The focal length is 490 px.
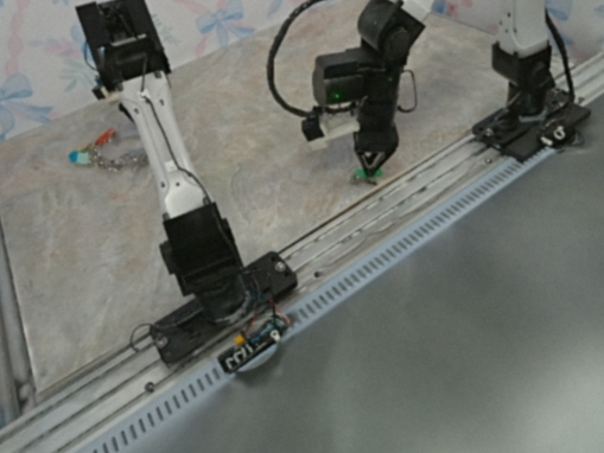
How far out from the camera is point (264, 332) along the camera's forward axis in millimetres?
678

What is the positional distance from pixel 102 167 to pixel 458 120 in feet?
2.326

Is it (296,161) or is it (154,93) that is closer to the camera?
(154,93)

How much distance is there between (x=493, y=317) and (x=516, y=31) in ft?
1.380

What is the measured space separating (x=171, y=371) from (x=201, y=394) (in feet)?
0.187

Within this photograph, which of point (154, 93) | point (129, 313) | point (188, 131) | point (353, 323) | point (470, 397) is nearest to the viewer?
point (470, 397)

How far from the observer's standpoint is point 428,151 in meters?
0.870

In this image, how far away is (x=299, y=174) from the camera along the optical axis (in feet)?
2.888

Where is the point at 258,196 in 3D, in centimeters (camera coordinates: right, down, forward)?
(-7.7, -5.8, 86.0)

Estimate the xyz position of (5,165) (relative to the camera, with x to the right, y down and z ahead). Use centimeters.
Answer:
(-64.0, -13.7, 105.1)

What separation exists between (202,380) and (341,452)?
0.190 metres

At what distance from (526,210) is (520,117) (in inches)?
7.59

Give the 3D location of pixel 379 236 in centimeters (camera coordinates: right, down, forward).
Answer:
(11.6, 0.9, 75.9)

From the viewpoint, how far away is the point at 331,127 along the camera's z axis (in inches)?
30.38

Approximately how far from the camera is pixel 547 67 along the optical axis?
0.745 m

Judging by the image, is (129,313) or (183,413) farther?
(129,313)

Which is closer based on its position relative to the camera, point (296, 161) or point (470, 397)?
point (470, 397)

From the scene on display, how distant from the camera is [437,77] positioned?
1021 millimetres

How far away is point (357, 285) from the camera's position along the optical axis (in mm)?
705

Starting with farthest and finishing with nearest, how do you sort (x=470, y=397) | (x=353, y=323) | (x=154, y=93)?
(x=353, y=323)
(x=154, y=93)
(x=470, y=397)

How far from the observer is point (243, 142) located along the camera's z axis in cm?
97.2

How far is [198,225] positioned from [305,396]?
0.770 ft

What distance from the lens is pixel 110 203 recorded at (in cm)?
91.0
